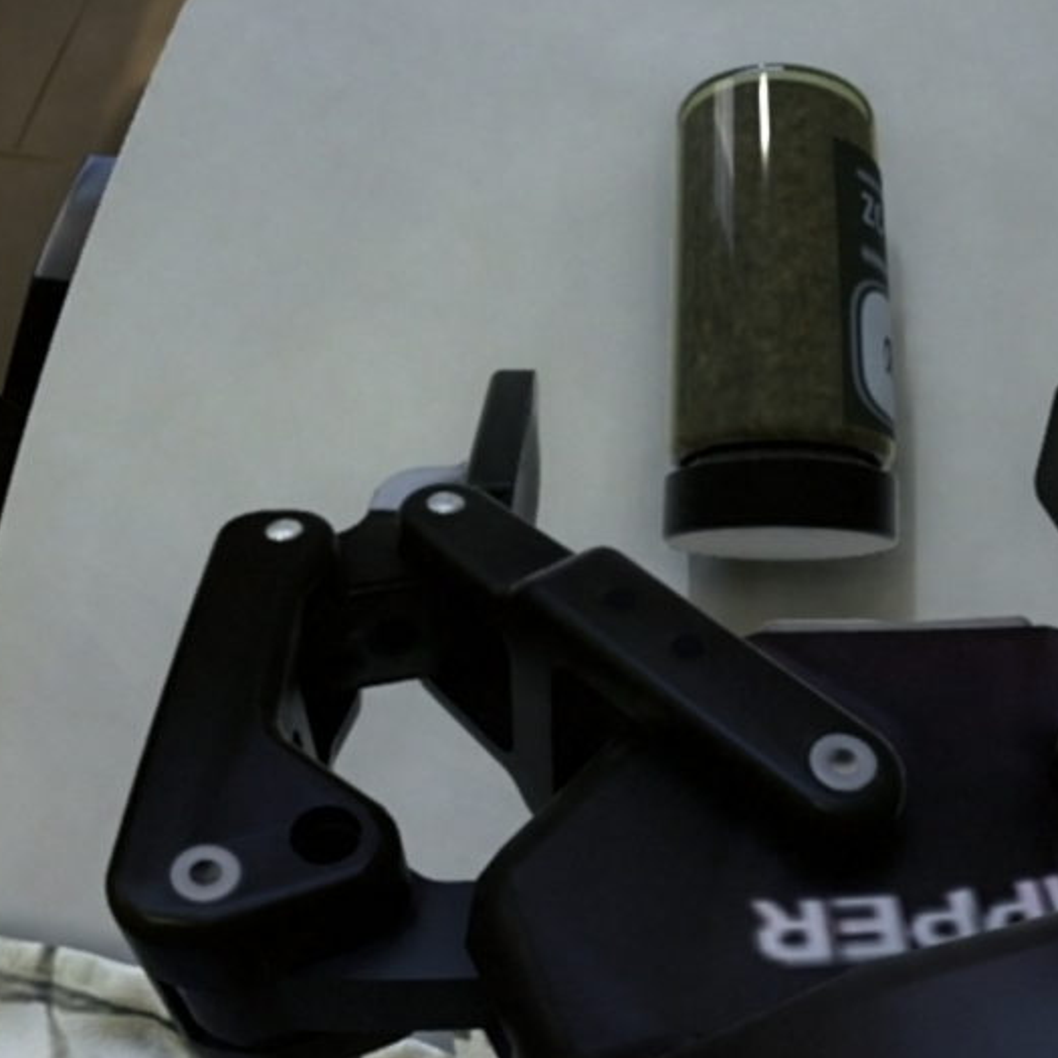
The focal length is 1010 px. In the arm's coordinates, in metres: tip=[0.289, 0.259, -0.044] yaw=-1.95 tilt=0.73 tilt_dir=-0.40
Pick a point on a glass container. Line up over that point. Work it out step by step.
Glass container: at (756, 352)
Spot straight below the gripper: (755, 448)
Offset right in the image ≈ -0.006 m
Offset up in the image ≈ 0.007 m
Image right, in the arm's axes = (cos(yaw), sin(yaw)) = (cos(-1.95), sin(-1.95)) = (-0.370, -0.929)
Image up, in the arm's axes = (-sin(yaw), cos(yaw)) = (0.929, -0.370)
Move = offset right × image right + offset up × image up = -0.006 × (-0.370, -0.929) + 0.007 × (0.929, -0.370) = (0.009, 0.003) m
New position = tip + move = (0.289, 0.259) + (0.009, 0.003) = (0.298, 0.262) m
Distance to move = √(0.009² + 0.003²) = 0.009 m
Lined up before moving (within 0.02 m)? 0.009 < 0.02, so yes
